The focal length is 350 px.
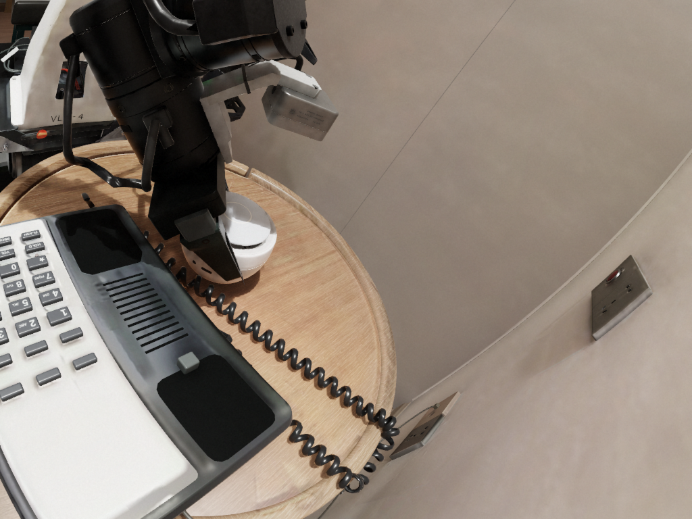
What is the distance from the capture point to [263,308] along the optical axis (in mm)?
298

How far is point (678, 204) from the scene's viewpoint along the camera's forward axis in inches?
14.32

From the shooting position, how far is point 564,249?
2.169 feet

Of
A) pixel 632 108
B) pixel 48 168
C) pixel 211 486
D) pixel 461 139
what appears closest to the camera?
pixel 211 486

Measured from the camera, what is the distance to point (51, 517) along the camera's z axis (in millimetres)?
75

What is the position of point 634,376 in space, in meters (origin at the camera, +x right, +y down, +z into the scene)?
(0.221, 0.090, 0.196)

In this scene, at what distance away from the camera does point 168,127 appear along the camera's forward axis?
165 mm

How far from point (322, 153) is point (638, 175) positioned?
2.710ft

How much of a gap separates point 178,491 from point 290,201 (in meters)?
0.358

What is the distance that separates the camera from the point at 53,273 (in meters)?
0.161

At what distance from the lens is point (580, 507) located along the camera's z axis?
0.435ft

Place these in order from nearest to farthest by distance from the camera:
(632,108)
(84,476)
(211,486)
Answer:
(84,476) < (211,486) < (632,108)

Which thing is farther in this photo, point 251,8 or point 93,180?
point 93,180

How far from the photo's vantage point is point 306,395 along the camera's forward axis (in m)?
0.261

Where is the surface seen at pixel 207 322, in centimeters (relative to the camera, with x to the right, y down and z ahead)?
(-8.5, 3.9, 20.3)

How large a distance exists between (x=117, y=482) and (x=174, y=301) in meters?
0.118

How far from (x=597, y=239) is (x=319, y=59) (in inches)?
34.89

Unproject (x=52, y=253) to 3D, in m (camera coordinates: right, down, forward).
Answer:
(-0.187, -0.004, 0.170)

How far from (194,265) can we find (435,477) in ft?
1.112

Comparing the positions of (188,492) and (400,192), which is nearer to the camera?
(188,492)

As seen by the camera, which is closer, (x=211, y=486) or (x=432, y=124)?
(x=211, y=486)

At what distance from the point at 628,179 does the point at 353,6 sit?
839 mm

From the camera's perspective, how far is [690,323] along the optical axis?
172mm
